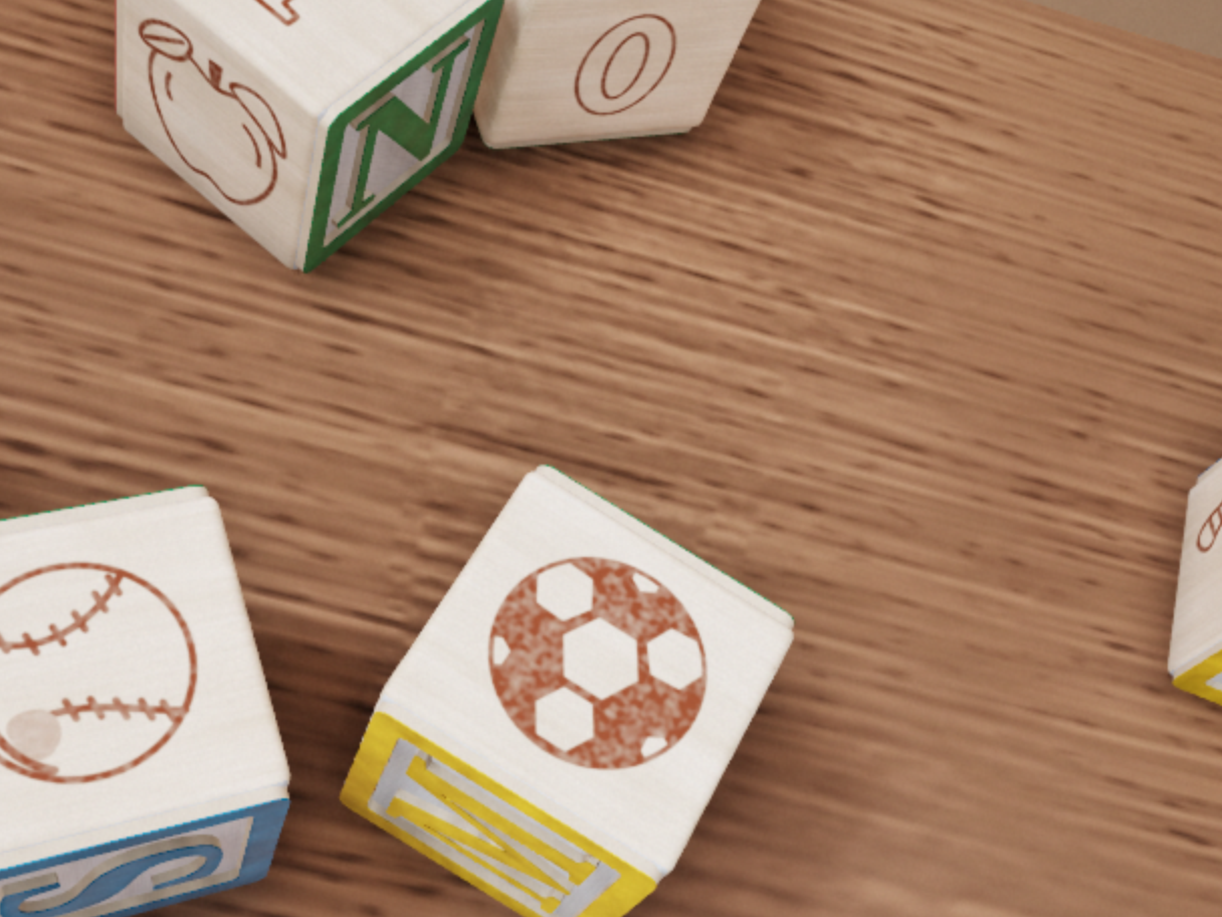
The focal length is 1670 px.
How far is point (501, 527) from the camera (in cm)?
15.4
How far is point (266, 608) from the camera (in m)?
0.176
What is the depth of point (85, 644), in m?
0.139
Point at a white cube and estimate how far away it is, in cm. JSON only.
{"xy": [561, 751], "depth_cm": 14.6}
